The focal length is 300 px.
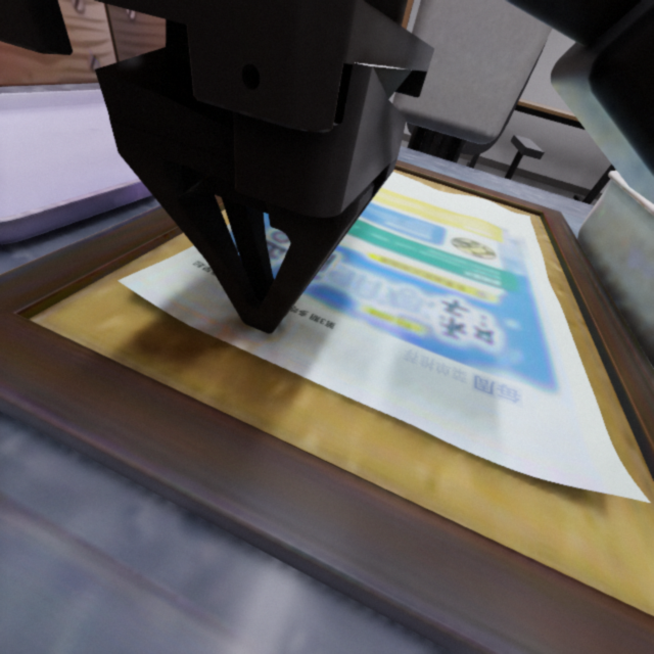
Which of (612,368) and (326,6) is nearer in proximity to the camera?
(326,6)

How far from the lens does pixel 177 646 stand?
77 mm

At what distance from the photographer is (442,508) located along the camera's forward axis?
9.8 centimetres

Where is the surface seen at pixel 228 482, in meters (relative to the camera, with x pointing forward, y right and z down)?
(0.087, -0.028, 0.045)

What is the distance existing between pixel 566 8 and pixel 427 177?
326 mm

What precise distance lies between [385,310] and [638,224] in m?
0.20

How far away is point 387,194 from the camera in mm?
290

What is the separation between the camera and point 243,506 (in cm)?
8.3

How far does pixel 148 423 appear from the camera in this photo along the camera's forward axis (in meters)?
0.09

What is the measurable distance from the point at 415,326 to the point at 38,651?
16.2 cm

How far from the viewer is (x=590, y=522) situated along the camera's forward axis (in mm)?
103

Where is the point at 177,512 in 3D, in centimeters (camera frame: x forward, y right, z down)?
(9.7, -4.8, 5.9)

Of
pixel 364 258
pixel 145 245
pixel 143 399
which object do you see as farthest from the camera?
pixel 364 258

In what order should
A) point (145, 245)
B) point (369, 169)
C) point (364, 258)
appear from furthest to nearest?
point (364, 258)
point (145, 245)
point (369, 169)

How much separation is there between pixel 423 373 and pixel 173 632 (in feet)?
0.38

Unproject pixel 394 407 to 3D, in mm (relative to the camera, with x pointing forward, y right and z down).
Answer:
(118, 26, 31)

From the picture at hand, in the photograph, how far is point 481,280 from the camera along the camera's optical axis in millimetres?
203

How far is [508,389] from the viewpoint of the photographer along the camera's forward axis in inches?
5.29

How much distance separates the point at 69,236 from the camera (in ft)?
0.60

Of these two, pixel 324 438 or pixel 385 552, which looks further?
pixel 324 438

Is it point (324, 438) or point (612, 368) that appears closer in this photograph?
point (324, 438)

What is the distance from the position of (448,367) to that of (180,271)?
13.6 centimetres

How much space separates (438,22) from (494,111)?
0.13 meters
